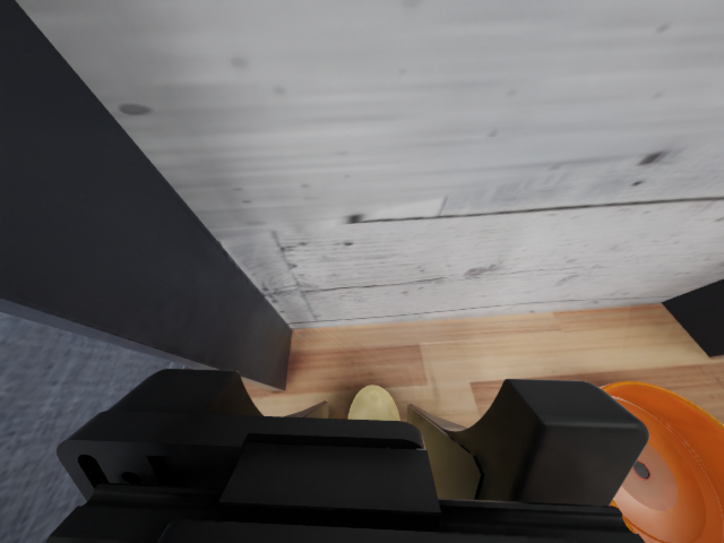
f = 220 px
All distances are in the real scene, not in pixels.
Going straight from the point at (610, 352) to the point at (481, 315) covers 9.6 cm.
Relative to the camera, the point at (419, 440) sits at a depth of 3.6 cm.
Looking at the point at (481, 315) and the point at (278, 402), what sits nearer the lens is the point at (278, 402).
The depth of the point at (367, 475) is 3.2 cm.
The camera's distance to the point at (604, 356) comes out to 17.0 cm.
